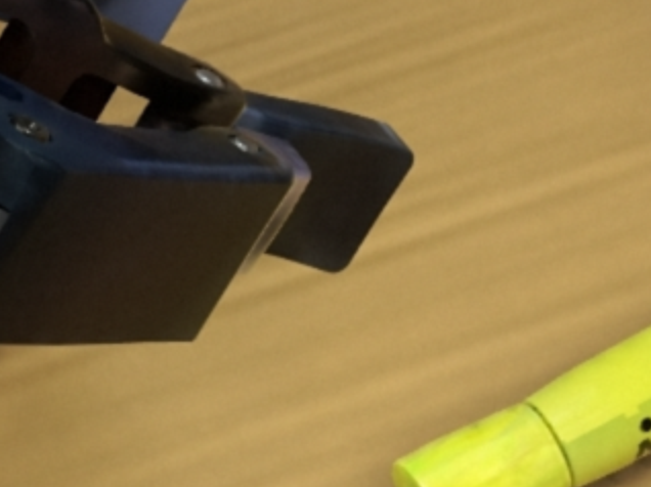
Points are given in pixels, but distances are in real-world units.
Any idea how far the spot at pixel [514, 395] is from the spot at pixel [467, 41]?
I get 83 mm.

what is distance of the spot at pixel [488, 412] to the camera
Maybe 711 mm.

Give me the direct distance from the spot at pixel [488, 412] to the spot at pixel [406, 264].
About 37 mm.

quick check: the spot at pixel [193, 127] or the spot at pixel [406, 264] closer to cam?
The spot at pixel [193, 127] is closer to the camera.

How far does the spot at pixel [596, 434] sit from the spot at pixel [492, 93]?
Around 94 mm, point to point.

